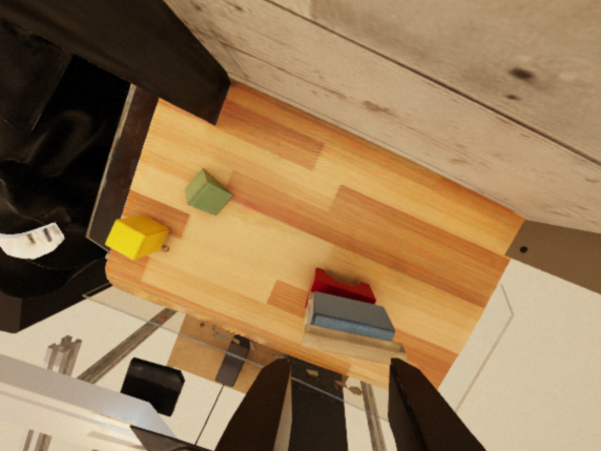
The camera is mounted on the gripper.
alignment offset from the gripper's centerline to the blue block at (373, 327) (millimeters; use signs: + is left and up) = (-28, -14)
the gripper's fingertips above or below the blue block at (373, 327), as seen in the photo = below
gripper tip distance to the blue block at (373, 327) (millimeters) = 64
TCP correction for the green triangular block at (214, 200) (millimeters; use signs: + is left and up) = (112, 71)
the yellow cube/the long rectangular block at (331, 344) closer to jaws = long rectangular block
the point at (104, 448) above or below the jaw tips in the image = below
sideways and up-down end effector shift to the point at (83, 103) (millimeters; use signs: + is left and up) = (309, 189)
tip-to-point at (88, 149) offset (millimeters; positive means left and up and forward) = (330, 136, 211)
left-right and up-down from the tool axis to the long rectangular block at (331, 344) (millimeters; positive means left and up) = (2, -19)
